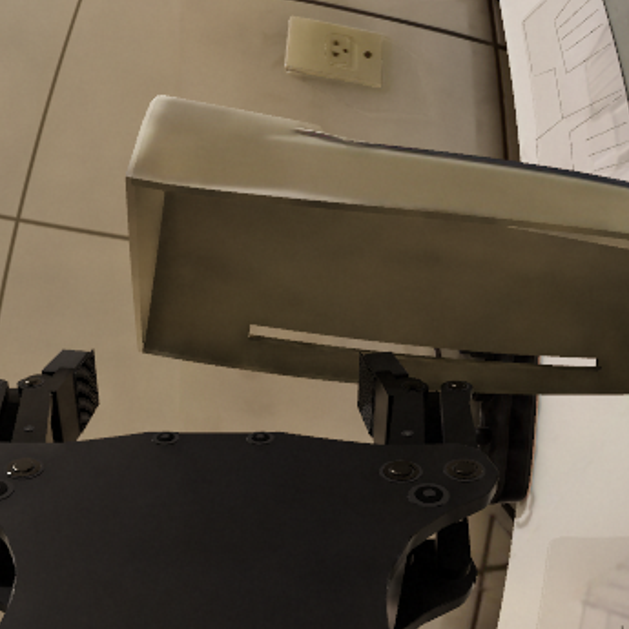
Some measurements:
Is the spot at pixel 433,303 at a shallower depth than the spot at pixel 252,134? Reply YES or NO. NO.
I'm trying to figure out if the spot at pixel 205,203 or the spot at pixel 288,199 is closer to the camera. Which? spot at pixel 288,199
Let me know the depth of the beige cover seen at 239,221. Measure in mm. Leave out the unit. 268
